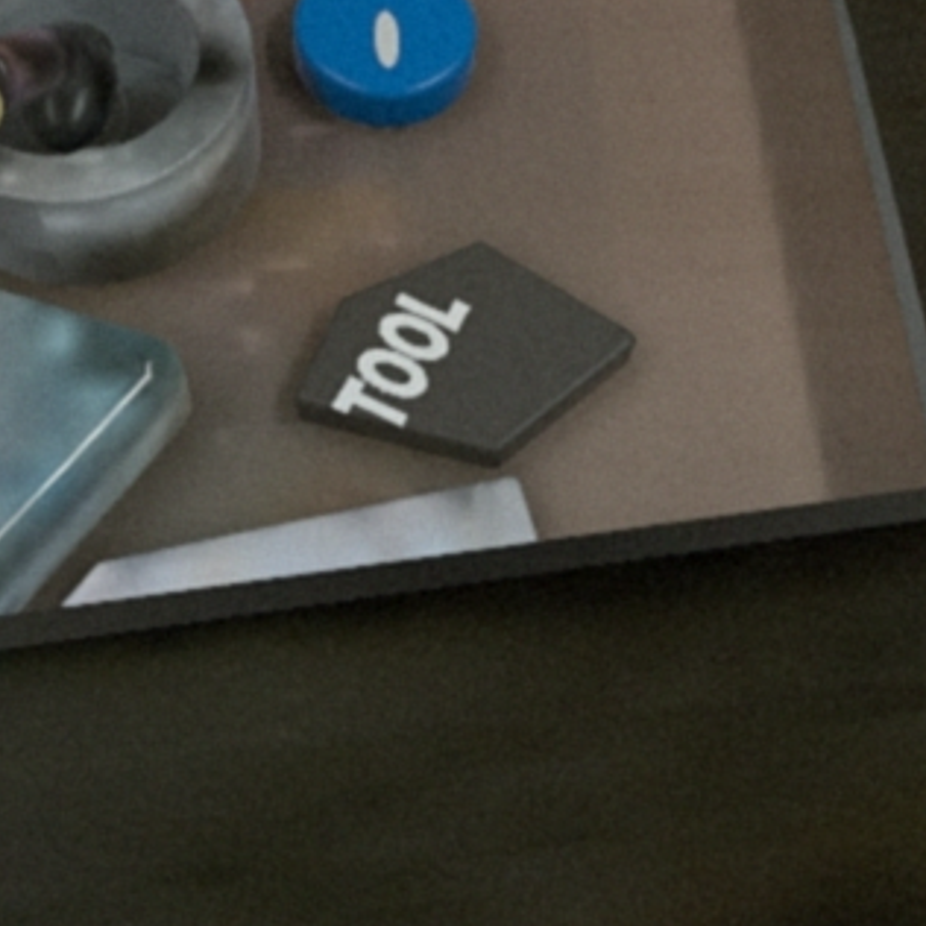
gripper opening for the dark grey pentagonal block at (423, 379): 7.5 centimeters
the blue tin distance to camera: 46.9 centimeters
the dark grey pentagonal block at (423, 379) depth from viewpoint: 41.4 centimeters
